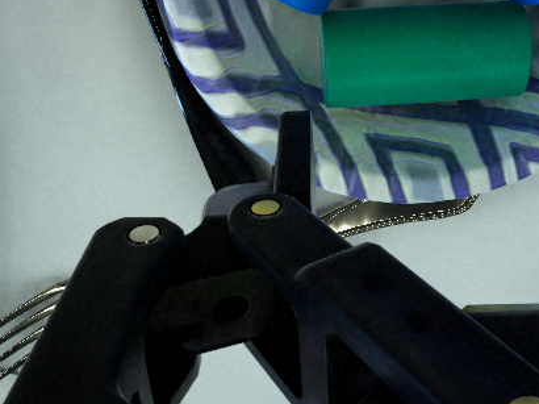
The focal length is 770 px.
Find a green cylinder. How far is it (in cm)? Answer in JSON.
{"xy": [460, 32], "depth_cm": 21.9}
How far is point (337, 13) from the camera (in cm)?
22.2
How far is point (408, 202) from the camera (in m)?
0.234
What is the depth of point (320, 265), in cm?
9.9
